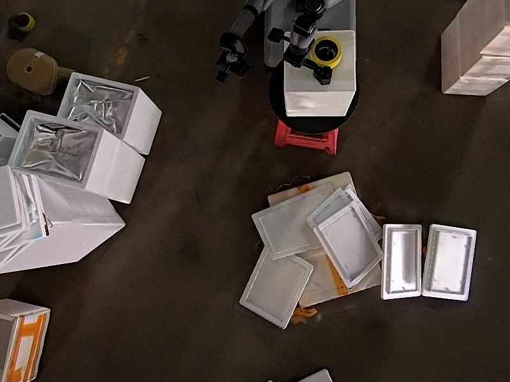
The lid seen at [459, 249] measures 0.22 m across.
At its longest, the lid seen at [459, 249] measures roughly 0.35 m.
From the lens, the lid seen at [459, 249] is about 2.26 m away.
